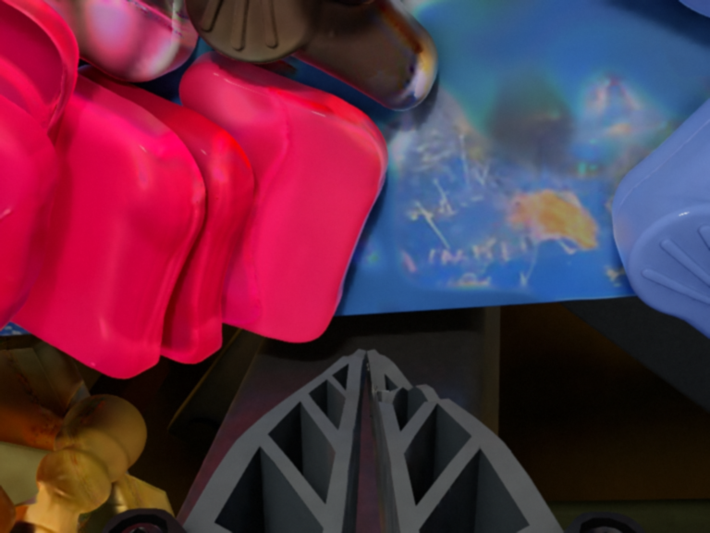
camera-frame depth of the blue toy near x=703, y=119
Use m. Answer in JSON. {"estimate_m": 0.223}
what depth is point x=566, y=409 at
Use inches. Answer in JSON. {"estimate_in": 36.7}
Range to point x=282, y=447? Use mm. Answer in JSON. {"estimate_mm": 99}
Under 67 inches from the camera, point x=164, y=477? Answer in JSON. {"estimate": true}
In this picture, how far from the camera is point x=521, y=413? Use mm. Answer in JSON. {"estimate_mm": 950}
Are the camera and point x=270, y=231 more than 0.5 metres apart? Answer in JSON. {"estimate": false}
